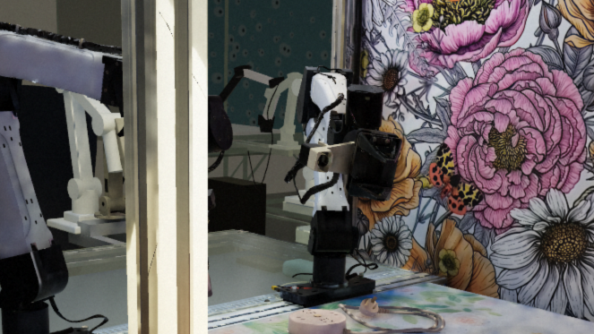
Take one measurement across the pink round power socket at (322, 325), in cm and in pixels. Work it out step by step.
Real size ≈ 9.7 cm
Edge pixels: (287, 325), (346, 325)
Size in pixels = 346 − 287 = 59 px
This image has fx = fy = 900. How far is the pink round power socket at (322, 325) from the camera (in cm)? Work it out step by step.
Distance = focal length × real size ÷ size in pixels = 900 × 9.7 ÷ 59 = 148.0 cm
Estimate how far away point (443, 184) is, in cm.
192.4
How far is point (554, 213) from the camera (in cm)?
174.9
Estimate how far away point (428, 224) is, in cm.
196.4
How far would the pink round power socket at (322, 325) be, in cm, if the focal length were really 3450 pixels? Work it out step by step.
Distance = focal length × real size ÷ size in pixels = 3450 × 9.7 ÷ 59 = 567.2 cm
